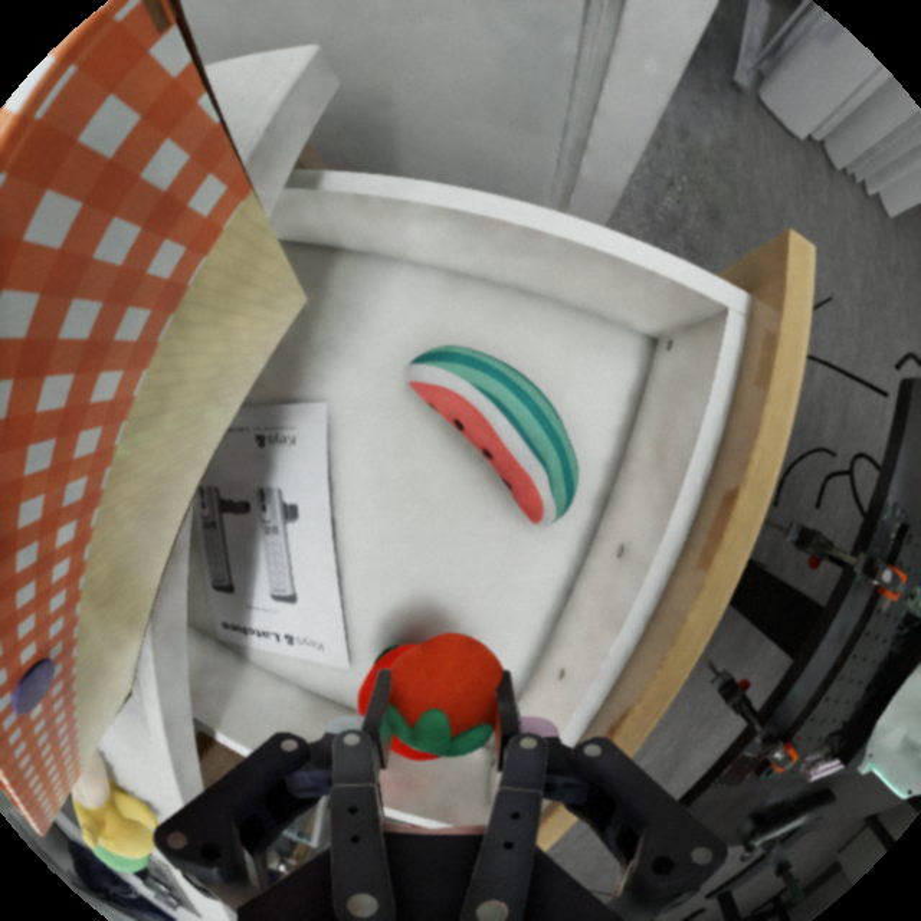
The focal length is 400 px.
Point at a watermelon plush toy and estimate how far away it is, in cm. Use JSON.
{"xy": [525, 425], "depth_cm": 20.2}
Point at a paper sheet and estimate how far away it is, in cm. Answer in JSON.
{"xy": [251, 589], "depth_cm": 29.2}
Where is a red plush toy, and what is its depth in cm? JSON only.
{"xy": [432, 690], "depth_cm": 12.1}
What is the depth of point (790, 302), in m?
0.12
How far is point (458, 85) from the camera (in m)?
0.18
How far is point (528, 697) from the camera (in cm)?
26.7
